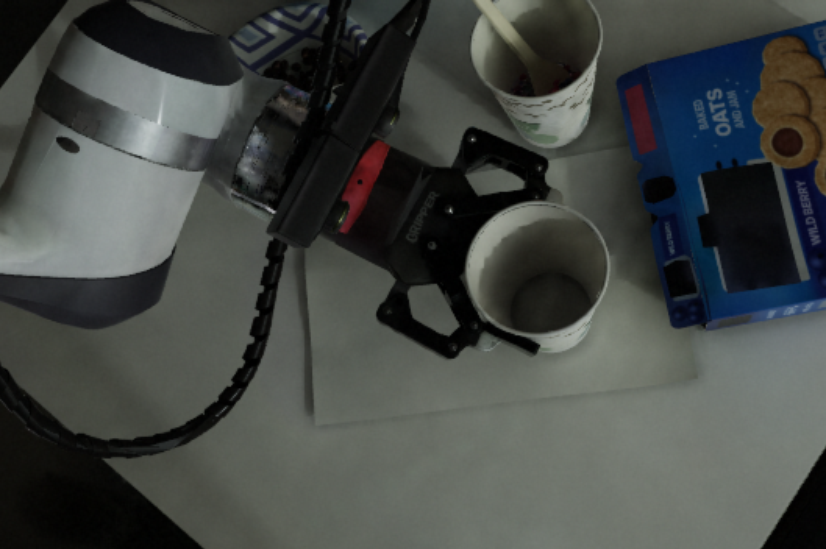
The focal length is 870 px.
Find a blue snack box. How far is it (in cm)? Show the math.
Position in the image: (744, 201)
Edge pixels: (741, 40), (807, 313)
Size in the image = sqrt((807 - 741)^2 + (313 - 40)^2) = 281 px
Real size ≈ 20.1 cm
Depth = focal length * real size / size in the image = 870 * 20.1 / 281 = 62.2 cm
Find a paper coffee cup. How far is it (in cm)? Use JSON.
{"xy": [547, 278], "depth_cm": 64.2}
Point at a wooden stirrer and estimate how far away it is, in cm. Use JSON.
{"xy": [539, 80], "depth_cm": 64.5}
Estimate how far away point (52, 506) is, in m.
1.525
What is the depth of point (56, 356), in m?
0.731
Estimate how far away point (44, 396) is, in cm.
72.4
